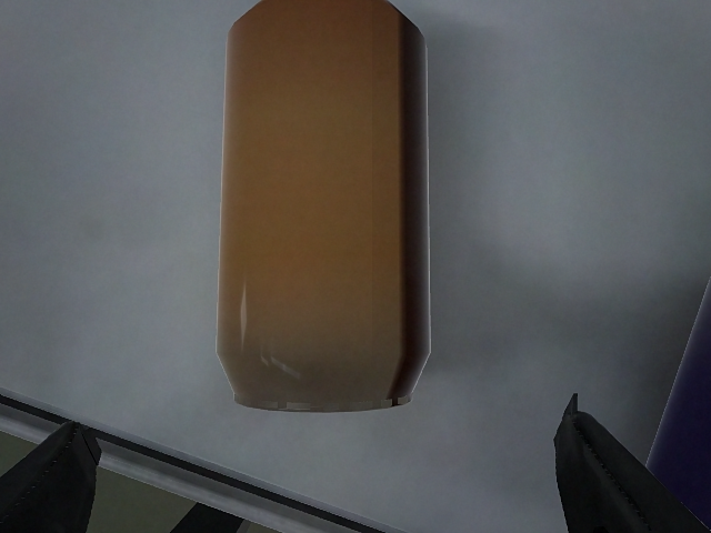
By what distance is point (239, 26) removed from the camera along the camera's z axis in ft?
0.502

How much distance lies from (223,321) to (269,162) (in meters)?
0.045

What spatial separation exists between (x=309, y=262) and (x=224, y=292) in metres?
0.029

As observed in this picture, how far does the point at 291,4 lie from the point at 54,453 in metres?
0.120

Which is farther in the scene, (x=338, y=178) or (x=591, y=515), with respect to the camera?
(x=338, y=178)

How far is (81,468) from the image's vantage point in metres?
0.100

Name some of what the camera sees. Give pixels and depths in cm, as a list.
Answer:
- brown container (327, 224): 13.5 cm

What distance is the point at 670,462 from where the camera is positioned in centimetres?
16.2

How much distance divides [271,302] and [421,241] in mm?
47

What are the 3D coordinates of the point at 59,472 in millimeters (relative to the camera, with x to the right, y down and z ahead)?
(-51, 36, 92)

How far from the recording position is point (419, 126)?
0.155 metres

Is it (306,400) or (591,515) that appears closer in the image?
(591,515)

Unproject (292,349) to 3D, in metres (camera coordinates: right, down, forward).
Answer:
(-0.016, 0.021, 0.132)

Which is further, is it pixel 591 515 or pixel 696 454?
pixel 696 454

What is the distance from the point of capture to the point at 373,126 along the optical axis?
0.464ft

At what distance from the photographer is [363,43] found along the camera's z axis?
0.143 meters

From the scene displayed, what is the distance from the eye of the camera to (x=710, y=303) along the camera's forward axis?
174 millimetres

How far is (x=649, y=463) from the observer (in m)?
0.173
